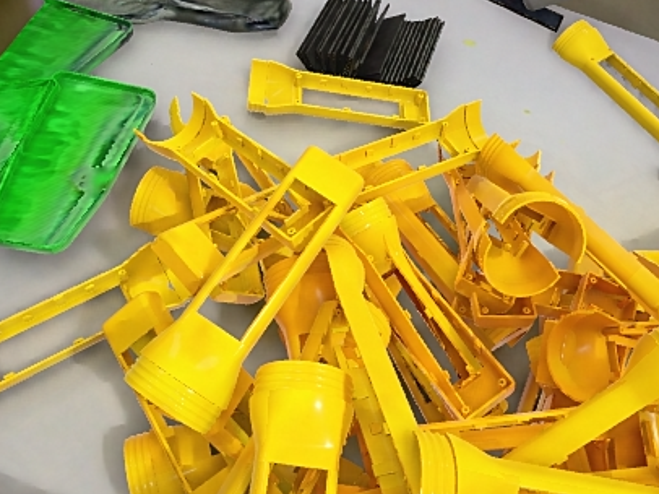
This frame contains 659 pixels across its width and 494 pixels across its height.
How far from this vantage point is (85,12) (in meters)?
0.553

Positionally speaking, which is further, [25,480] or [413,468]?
[25,480]

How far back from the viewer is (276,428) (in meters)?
0.290

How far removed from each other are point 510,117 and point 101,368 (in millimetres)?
422

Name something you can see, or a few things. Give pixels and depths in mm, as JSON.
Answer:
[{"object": "black solar panel", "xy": [544, 20], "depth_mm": 658}, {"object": "yellow casing", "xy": [193, 142], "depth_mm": 443}]

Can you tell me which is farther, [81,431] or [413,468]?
[81,431]

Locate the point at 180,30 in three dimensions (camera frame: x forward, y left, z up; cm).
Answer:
(57.6, 13.9, 20.4)

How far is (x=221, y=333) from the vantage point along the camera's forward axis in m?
0.317

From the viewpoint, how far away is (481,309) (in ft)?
1.355

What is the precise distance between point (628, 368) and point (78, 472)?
0.324 m

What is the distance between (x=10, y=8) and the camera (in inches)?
20.61

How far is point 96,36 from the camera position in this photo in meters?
0.544

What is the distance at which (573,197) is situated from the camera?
1.802 feet

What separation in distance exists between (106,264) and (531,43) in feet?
1.578

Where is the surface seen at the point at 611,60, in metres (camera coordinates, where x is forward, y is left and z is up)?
(0.641, -0.301, 0.198)

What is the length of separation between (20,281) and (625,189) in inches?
20.32

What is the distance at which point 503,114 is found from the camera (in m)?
0.586

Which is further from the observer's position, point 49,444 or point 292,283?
point 49,444
